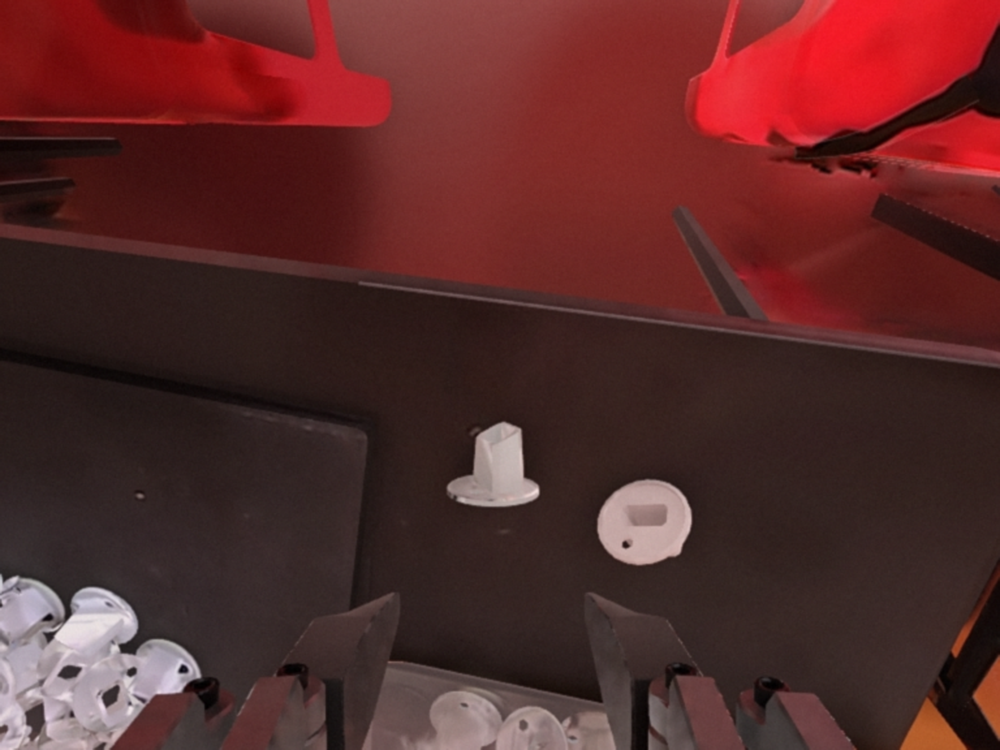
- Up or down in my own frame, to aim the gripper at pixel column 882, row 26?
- In the gripper's own frame, the vertical direction toward pixel column 882, row 26 is up.
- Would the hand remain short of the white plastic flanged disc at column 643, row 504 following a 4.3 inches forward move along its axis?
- Nope
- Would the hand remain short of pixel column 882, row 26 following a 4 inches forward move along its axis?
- Yep
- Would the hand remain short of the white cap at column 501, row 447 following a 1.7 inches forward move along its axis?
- Yep
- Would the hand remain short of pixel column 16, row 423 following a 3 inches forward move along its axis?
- Yep
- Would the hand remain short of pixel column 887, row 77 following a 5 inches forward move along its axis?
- Yep
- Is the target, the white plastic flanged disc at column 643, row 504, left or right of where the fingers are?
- To grasp the white plastic flanged disc at column 643, row 504, the jaws have to slide right.
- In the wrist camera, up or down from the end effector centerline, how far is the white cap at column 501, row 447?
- To line the gripper up with the white cap at column 501, row 447 in its own frame, it must move 1.3 inches up.
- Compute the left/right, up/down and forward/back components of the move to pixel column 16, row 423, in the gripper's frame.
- In the end effector's own frame, reaching pixel column 16, row 423 takes a move of 8.0 inches left, 1.5 inches up and 4.0 inches forward.
